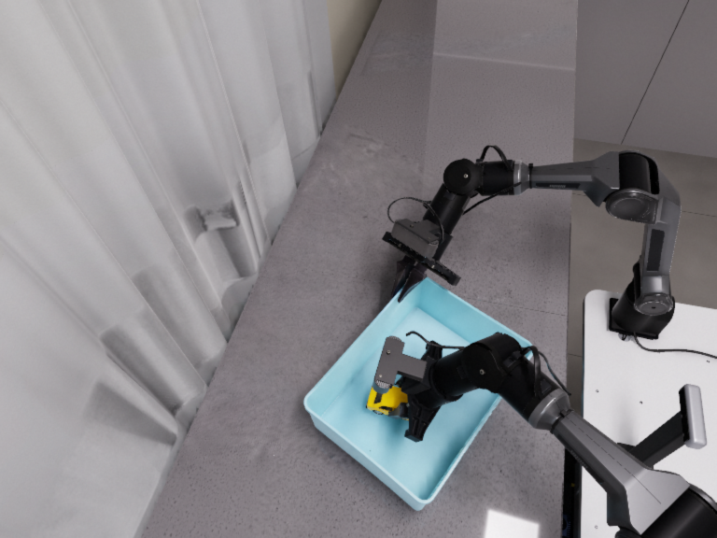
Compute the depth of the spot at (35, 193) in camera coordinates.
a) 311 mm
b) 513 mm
b
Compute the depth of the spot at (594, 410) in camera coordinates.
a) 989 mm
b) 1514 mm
a
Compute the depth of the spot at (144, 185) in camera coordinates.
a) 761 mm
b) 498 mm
a
